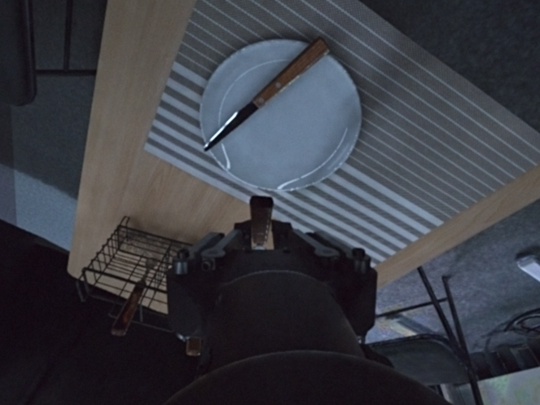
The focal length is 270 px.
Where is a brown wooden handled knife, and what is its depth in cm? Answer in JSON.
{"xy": [285, 76], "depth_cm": 29.3}
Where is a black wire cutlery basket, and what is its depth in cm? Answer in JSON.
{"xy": [160, 313], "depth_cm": 46.7}
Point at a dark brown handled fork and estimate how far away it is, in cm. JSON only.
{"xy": [256, 203], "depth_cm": 19.3}
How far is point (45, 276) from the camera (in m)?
1.293
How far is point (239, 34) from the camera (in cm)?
30.1
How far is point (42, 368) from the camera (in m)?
1.125
